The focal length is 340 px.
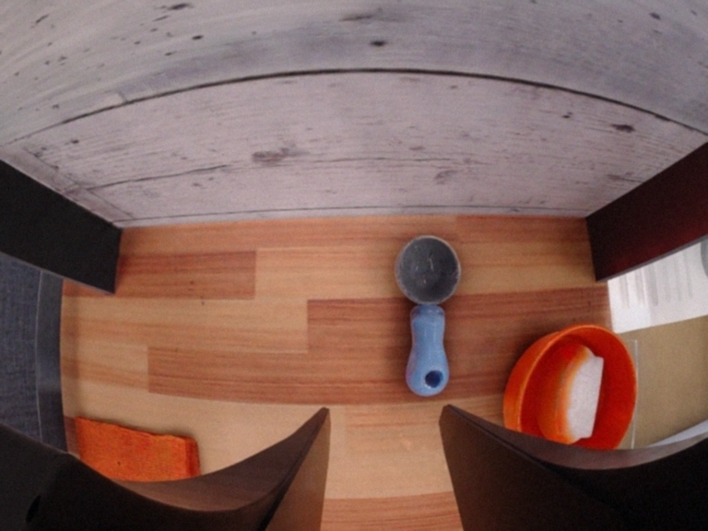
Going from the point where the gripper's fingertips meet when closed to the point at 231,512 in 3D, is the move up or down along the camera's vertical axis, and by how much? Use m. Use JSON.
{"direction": "up", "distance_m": 0.029}

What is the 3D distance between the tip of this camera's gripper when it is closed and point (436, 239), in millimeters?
99

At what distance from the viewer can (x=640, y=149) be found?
0.11m

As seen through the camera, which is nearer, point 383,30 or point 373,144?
point 383,30

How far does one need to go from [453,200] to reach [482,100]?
87 mm

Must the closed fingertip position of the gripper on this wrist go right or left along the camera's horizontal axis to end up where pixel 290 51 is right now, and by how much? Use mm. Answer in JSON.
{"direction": "left", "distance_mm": 28}

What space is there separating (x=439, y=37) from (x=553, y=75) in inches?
1.52

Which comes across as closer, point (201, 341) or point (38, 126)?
point (38, 126)

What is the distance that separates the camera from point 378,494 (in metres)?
0.17

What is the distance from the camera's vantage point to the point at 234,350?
186 mm

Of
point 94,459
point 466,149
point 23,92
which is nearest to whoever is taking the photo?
point 23,92

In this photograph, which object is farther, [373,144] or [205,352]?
[205,352]

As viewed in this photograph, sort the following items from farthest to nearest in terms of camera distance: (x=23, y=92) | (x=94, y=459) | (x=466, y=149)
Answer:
(x=94, y=459), (x=466, y=149), (x=23, y=92)

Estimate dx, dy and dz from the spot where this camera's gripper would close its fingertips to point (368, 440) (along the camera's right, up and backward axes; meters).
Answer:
(-0.004, -0.044, -0.060)

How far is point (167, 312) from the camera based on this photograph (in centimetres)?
19.1

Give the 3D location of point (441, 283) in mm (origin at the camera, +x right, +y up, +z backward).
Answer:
(49, -10, -189)

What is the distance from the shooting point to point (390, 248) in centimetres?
19.8

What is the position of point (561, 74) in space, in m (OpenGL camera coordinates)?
(0.061, 0.057, -0.077)

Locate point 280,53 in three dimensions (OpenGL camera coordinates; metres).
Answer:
(-0.019, 0.054, -0.074)

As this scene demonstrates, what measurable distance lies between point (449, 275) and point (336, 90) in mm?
125

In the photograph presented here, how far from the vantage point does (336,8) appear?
61 mm

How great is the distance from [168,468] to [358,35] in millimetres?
235

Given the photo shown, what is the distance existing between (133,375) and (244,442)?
0.09 meters

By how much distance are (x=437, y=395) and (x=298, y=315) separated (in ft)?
0.30

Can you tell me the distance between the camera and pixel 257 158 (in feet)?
0.42

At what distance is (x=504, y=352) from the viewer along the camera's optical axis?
0.18 m

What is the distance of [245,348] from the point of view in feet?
0.61
